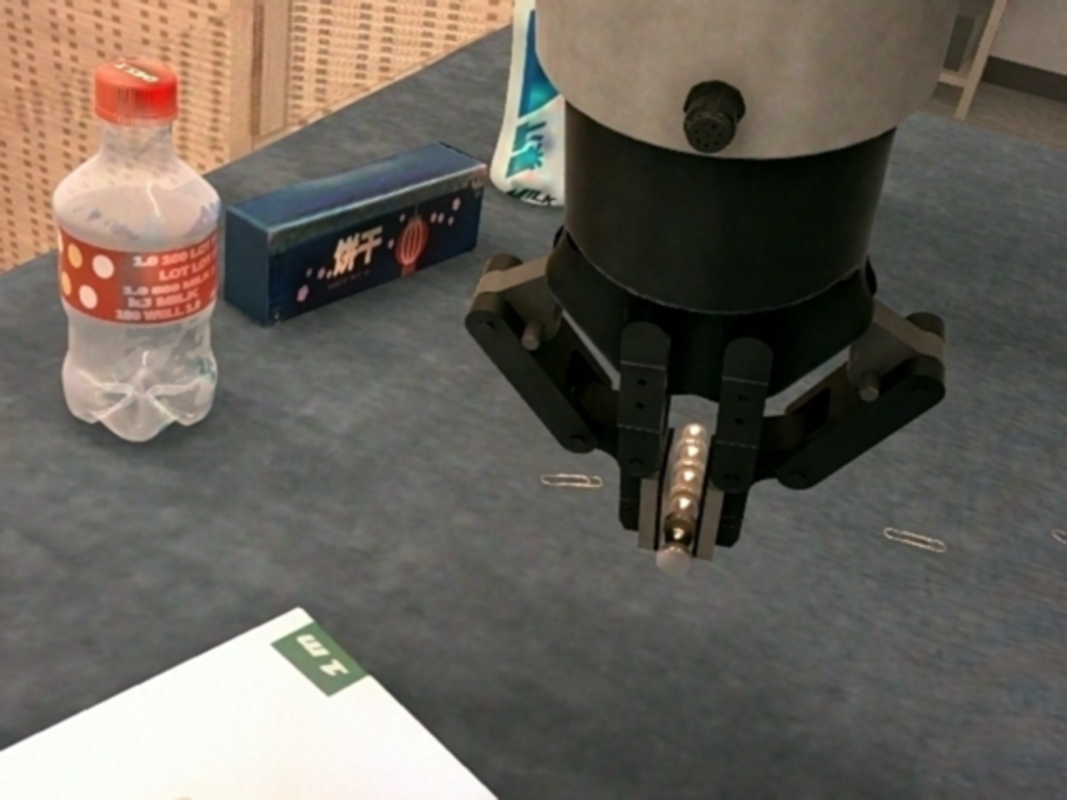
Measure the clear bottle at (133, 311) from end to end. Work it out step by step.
Actual span ≈ 12.9 cm
Edge pixels: (130, 440), (138, 128)
Span in pixels = sqrt((138 - 130)^2 + (440 - 128)^2) = 312 px
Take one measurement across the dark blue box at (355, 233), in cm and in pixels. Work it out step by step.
Actual span ≈ 6.4 cm
Edge pixels: (336, 171), (372, 288)
Span in pixels = sqrt((372 - 336)^2 + (288 - 171)^2) = 122 px
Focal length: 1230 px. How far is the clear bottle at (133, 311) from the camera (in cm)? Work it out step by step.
Distance from the camera = focal length * actual span / span in pixels = 1230 * 12.9 / 312 = 50.9 cm
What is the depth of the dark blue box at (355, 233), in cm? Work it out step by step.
Distance from the camera = focal length * actual span / span in pixels = 1230 * 6.4 / 122 = 64.5 cm
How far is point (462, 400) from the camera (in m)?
0.588
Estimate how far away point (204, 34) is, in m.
1.265
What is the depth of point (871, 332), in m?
0.313
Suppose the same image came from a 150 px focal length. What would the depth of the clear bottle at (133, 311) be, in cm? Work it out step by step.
Distance from the camera = focal length * actual span / span in pixels = 150 * 12.9 / 312 = 6.2 cm
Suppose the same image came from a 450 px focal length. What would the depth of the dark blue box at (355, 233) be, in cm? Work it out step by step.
Distance from the camera = focal length * actual span / span in pixels = 450 * 6.4 / 122 = 23.6 cm
